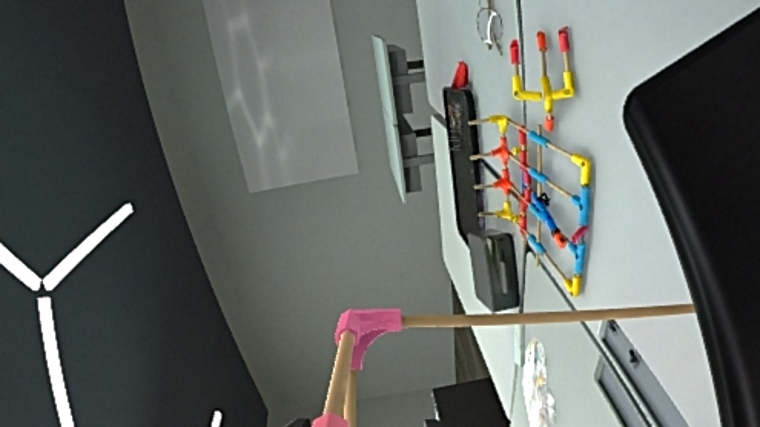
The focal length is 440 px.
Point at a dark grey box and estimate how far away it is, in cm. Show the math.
Location: (498, 264)
Edges: (489, 229), (500, 311)
Apparent size = sqrt((500 - 489)**2 + (311 - 229)**2) = 83 px
Physical size ~ 13.8 cm
Depth = focal length * physical size / apparent size = 440 * 13.8 / 83 = 73.2 cm
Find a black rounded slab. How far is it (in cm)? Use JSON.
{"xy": [469, 215], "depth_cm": 90.5}
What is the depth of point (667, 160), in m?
0.033
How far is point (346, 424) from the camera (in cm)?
9.3
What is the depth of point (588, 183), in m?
0.382
